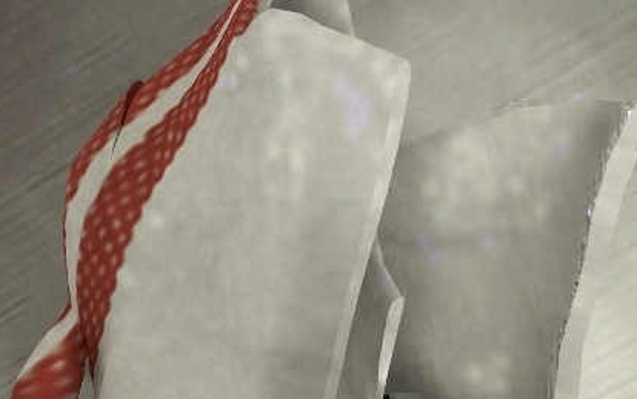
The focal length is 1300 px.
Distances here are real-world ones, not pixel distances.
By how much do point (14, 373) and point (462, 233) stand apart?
0.175 m

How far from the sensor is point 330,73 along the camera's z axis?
13.8cm

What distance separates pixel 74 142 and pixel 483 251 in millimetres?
149

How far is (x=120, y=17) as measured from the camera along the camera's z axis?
0.979 feet

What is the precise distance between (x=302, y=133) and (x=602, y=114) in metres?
0.045

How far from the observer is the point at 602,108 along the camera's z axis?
0.165 metres

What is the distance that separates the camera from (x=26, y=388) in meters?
0.153

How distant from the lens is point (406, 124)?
30.8 cm

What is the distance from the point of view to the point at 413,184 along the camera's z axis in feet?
0.594

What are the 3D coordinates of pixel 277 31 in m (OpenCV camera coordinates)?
(-0.004, -0.018, 0.137)

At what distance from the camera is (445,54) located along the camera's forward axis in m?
0.303

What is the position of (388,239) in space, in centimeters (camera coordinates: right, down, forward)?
(1.0, 0.6, 19.1)

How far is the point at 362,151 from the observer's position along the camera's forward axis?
14.1 cm

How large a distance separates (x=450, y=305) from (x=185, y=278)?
0.052m

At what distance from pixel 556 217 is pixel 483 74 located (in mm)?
135

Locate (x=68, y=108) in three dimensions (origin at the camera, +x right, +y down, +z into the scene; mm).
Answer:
(-59, -21, 305)

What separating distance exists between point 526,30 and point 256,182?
17.3cm

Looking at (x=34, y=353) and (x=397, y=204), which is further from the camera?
(x=397, y=204)

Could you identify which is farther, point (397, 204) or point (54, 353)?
point (397, 204)

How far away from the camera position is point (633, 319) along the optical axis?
326 mm
